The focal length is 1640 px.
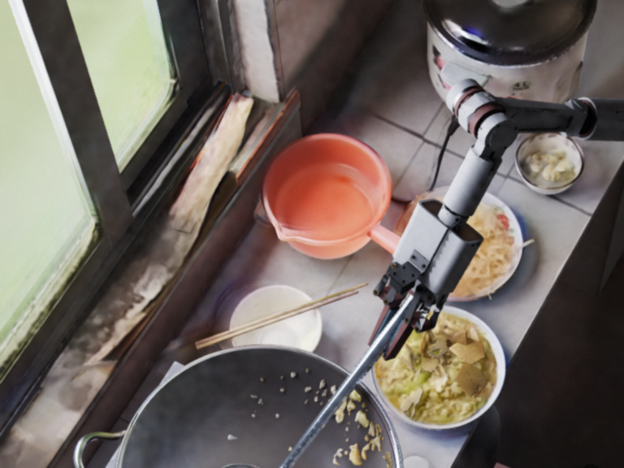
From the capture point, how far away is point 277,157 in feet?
7.742

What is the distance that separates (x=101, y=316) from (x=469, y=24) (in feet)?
2.142

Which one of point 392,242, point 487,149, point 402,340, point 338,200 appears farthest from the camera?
point 338,200

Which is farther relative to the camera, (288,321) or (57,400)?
(288,321)

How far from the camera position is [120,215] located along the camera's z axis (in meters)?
2.203

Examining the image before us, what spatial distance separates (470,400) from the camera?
222.2 cm

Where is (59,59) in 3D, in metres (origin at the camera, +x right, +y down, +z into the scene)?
(-0.285, -0.197, 1.854)

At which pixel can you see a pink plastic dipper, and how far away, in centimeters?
[322, 197], 242.6 centimeters

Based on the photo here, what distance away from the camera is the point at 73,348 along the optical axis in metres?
2.185

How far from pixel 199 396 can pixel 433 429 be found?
327mm

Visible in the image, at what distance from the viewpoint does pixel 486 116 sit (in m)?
1.902

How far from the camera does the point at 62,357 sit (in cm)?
218.0

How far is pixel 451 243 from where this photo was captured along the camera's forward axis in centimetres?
194.0

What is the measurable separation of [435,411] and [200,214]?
42.2cm

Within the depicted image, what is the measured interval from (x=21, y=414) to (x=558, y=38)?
2.945 ft

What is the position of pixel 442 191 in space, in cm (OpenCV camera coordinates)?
(19.0, -6.2, 238.6)

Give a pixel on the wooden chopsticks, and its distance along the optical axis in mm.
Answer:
[253,323], 2267 mm

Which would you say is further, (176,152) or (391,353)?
(176,152)

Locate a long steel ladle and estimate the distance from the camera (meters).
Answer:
(388, 331), 2.030 meters

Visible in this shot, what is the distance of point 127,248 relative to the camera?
2.238 metres
